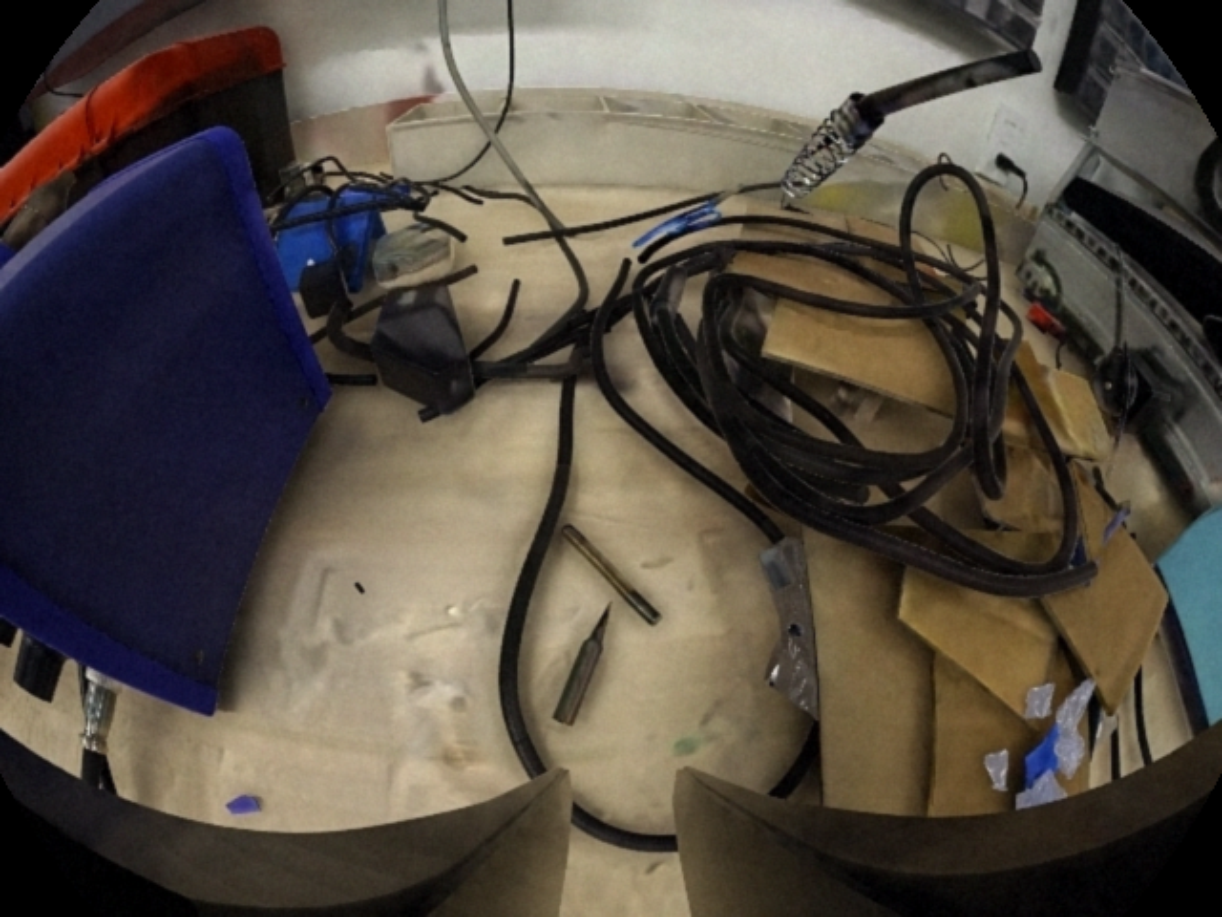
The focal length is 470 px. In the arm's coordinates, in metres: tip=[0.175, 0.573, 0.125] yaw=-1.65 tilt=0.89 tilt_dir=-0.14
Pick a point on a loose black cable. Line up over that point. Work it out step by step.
Loose black cable: at (545, 528)
Going straight down, the gripper lands at: (607, 780)
Gap right in the picture ≈ -0.023 m
Gap up in the picture ≈ 0.081 m
Picture right, in the arm's axes = (cos(yaw), sin(yaw)) = (cos(-1.65), sin(-1.65)) = (-0.079, -0.997)
Picture up, in the arm's axes = (-sin(yaw), cos(yaw)) = (0.997, -0.079)
Move = gap right * picture right + gap up * picture up = -0.023 * (-0.079, -0.997) + 0.081 * (0.997, -0.079) = (0.083, 0.017) m
Target = tip + move = (0.175, 0.573) + (0.083, 0.017) = (0.258, 0.590) m
Length of the move = sqrt(0.083^2 + 0.017^2) = 0.085 m
Lined up to begin with (within 0.02 m)? 0.085 >= 0.02, so no
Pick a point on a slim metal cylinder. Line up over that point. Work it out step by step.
Slim metal cylinder: at (608, 570)
Going straight down, the gripper lands at: (607, 780)
Gap right in the picture ≈ 0.000 m
Gap up in the picture ≈ 0.069 m
Picture right, in the arm's axes = (cos(yaw), sin(yaw)) = (cos(-1.65), sin(-1.65)) = (-0.079, -0.997)
Picture up, in the arm's axes = (-sin(yaw), cos(yaw)) = (0.997, -0.079)
Move = gap right * picture right + gap up * picture up = 0.000 * (-0.079, -0.997) + 0.069 * (0.997, -0.079) = (0.069, -0.005) m
Target = tip + move = (0.175, 0.573) + (0.069, -0.005) = (0.244, 0.568) m
Length of the move = sqrt(0.069^2 + (-0.005)^2) = 0.069 m
Lined up to begin with (within 0.02 m)? 0.069 >= 0.02, so no
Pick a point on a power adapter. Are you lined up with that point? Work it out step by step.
Power adapter: at (434, 341)
Going straight down, the gripper lands at: (607, 780)
Gap right in the picture ≈ -0.077 m
Gap up in the picture ≈ 0.160 m
Picture right, in the arm's axes = (cos(yaw), sin(yaw)) = (cos(-1.65), sin(-1.65)) = (-0.079, -0.997)
Picture up, in the arm's axes = (-sin(yaw), cos(yaw)) = (0.997, -0.079)
Move = gap right * picture right + gap up * picture up = -0.077 * (-0.079, -0.997) + 0.160 * (0.997, -0.079) = (0.166, 0.064) m
Target = tip + move = (0.175, 0.573) + (0.166, 0.064) = (0.341, 0.637) m
Length of the move = sqrt(0.166^2 + 0.064^2) = 0.178 m
Lined up (within 0.02 m)? 0.178 >= 0.02, so no
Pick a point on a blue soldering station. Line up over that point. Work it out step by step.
Blue soldering station: at (142, 354)
Going straight down, the gripper lands at: (607, 780)
Gap right in the picture ≈ -0.134 m
Gap up in the picture ≈ 0.077 m
Picture right, in the arm's axes = (cos(yaw), sin(yaw)) = (cos(-1.65), sin(-1.65)) = (-0.079, -0.997)
Picture up, in the arm's axes = (-sin(yaw), cos(yaw)) = (0.997, -0.079)
Move = gap right * picture right + gap up * picture up = -0.134 * (-0.079, -0.997) + 0.077 * (0.997, -0.079) = (0.087, 0.128) m
Target = tip + move = (0.175, 0.573) + (0.087, 0.128) = (0.262, 0.701) m
Length of the move = sqrt(0.087^2 + 0.128^2) = 0.155 m
Lined up to begin with (within 0.02 m)? 0.155 >= 0.02, so no
